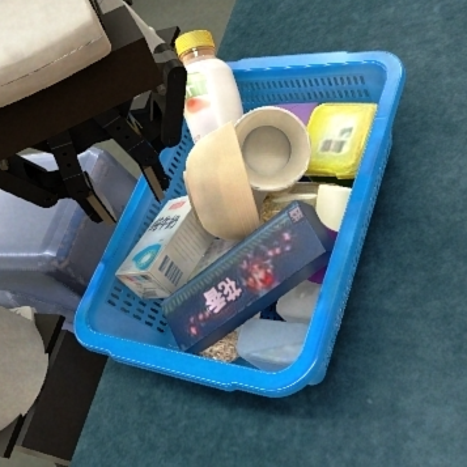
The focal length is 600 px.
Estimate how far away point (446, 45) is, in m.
0.707
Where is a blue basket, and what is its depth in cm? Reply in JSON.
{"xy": [90, 315], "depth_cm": 58.2}
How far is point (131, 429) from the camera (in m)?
0.622
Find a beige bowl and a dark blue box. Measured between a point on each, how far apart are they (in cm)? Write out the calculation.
Beige bowl: at (215, 183), depth ≈ 52.5 cm
Dark blue box: at (266, 258), depth ≈ 52.2 cm
Offset across the image ≈ 7.9 cm
Depth offset = 52.5 − 52.2 = 0.3 cm
Distance = √(offset across the image² + depth offset²) = √(7.9² + 0.3²) = 7.9 cm
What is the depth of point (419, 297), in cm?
56.1
